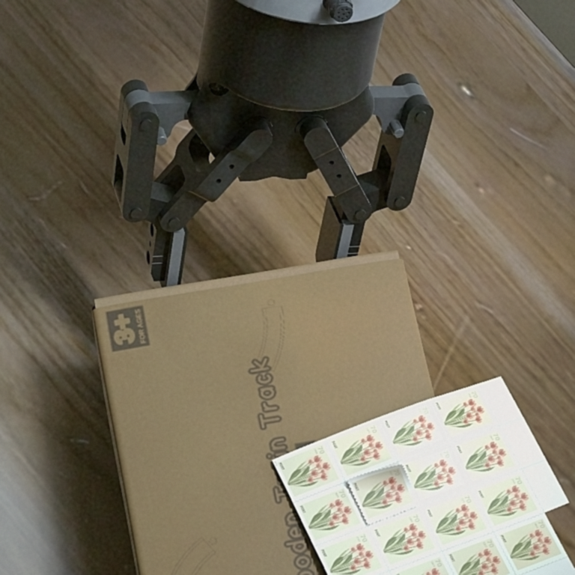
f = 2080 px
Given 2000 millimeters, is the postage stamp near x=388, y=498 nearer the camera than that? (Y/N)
Y
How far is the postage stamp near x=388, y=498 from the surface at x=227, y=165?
My estimate is 160 millimeters.
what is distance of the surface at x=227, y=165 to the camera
Its depth is about 903 millimeters.
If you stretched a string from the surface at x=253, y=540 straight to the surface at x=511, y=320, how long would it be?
Roughly 241 millimeters.
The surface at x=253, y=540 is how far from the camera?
886 millimeters, roughly.
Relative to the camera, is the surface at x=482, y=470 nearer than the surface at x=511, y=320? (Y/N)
Y
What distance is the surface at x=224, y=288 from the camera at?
Close to 943 millimeters.
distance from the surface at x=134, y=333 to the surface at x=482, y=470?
Somewhere around 166 millimeters.
